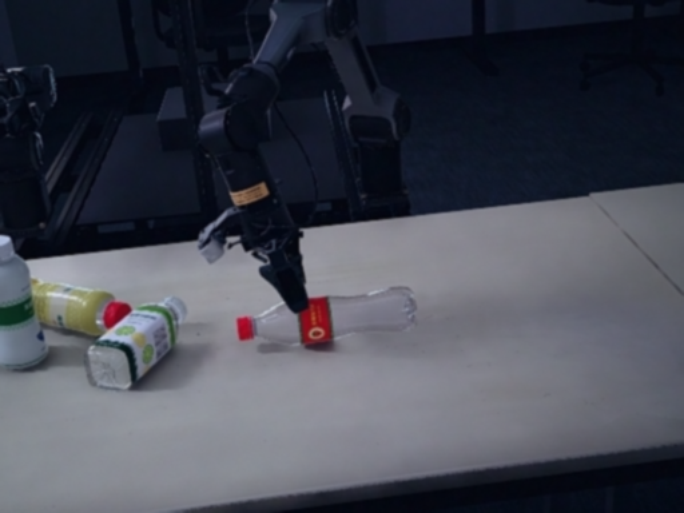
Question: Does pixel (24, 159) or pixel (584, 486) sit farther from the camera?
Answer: pixel (24, 159)

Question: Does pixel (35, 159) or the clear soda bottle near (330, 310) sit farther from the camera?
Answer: pixel (35, 159)

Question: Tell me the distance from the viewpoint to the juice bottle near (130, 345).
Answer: 119 centimetres

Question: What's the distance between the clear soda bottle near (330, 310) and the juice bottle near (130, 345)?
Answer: 25 centimetres

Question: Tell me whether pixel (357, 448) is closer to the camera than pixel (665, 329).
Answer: yes

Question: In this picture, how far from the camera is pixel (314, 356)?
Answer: 125 centimetres

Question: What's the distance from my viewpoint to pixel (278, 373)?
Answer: 121 centimetres

